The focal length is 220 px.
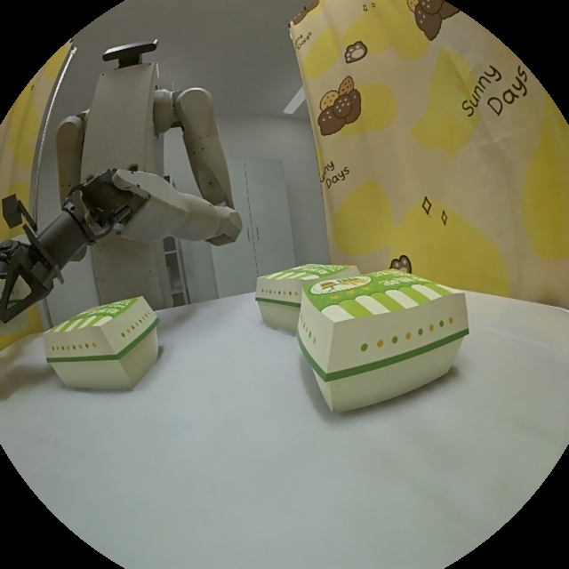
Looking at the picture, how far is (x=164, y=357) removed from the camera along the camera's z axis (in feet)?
0.767

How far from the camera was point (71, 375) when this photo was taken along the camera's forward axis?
0.147 m

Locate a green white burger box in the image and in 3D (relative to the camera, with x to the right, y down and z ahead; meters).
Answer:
(106,356), at (-0.161, 0.065, 0.150)

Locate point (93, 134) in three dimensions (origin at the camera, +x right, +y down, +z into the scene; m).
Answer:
(-0.482, -0.378, 0.328)

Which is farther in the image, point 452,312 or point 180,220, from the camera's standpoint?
point 180,220

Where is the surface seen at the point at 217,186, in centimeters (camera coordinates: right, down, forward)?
(-20.3, -29.7, 61.5)

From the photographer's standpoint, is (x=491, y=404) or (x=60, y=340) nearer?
(x=491, y=404)

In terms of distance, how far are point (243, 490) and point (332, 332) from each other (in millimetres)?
98

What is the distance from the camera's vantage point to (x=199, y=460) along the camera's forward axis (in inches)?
3.78

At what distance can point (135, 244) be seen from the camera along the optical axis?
0.474 meters

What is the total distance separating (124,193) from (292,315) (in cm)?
27.7

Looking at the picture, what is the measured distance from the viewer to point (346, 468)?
85 mm

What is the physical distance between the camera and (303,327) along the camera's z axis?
16.8 cm

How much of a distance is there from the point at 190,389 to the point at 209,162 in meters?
0.616

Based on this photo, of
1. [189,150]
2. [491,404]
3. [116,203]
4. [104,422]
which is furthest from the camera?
[189,150]

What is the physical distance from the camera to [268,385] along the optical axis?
0.173 m

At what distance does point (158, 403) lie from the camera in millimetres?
149

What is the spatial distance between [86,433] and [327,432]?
7.10 inches
